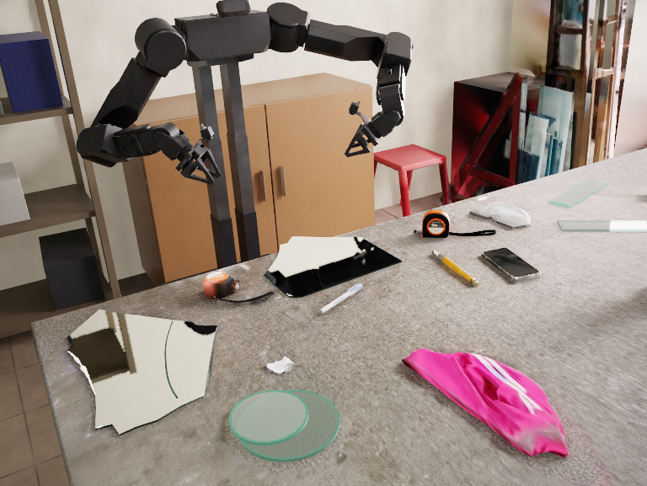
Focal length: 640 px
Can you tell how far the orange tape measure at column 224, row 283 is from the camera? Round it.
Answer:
Approx. 5 ft
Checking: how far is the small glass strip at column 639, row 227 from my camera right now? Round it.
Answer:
Approx. 5 ft
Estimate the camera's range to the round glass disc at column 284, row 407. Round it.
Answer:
Approx. 4 ft
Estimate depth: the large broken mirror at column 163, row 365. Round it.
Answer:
Approx. 4 ft
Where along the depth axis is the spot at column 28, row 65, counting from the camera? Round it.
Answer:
Approx. 8 ft
